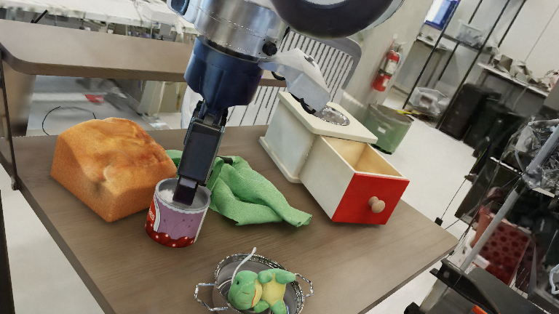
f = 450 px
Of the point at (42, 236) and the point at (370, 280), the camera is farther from the point at (42, 236).
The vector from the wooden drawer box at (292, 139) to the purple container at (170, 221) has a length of 0.340 m.
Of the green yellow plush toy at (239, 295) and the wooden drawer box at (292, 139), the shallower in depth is the green yellow plush toy.
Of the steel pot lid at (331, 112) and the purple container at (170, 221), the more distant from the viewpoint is the steel pot lid.
